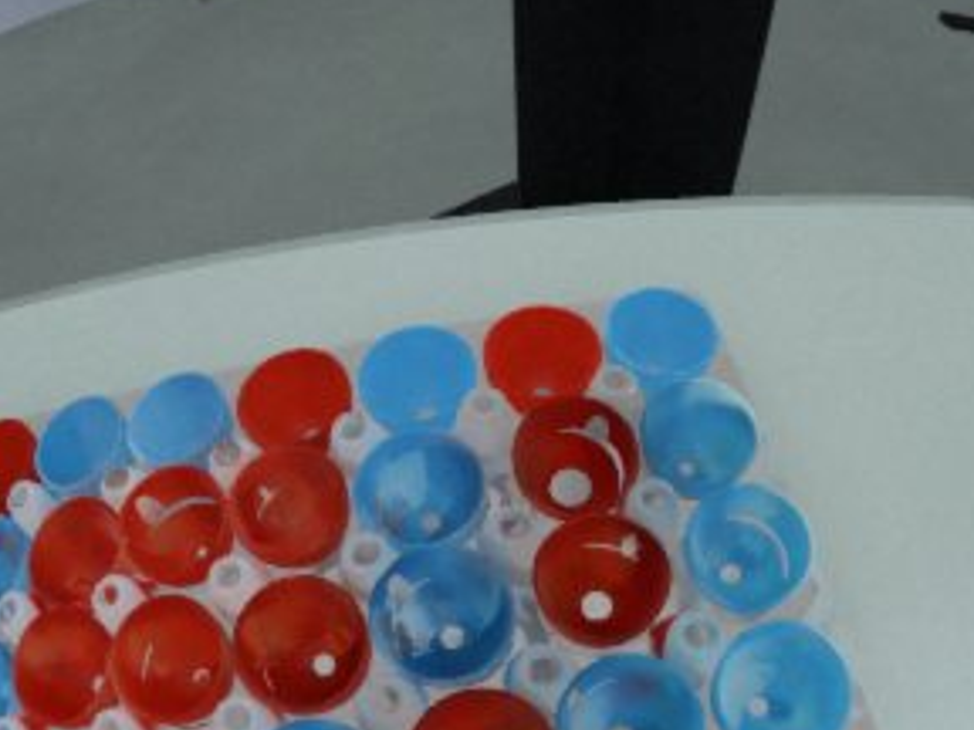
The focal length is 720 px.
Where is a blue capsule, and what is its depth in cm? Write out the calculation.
Position in the image: (393, 464)
Edge pixels: (352, 491), (487, 491)
Span in pixels = 487 - 352 = 135 px
Physical span: about 3.1 cm
Depth = focal length * physical span / span in pixels = 720 * 3.1 / 135 = 16.5 cm
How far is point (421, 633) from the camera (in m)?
0.159
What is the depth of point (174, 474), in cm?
16.2
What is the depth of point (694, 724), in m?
0.134
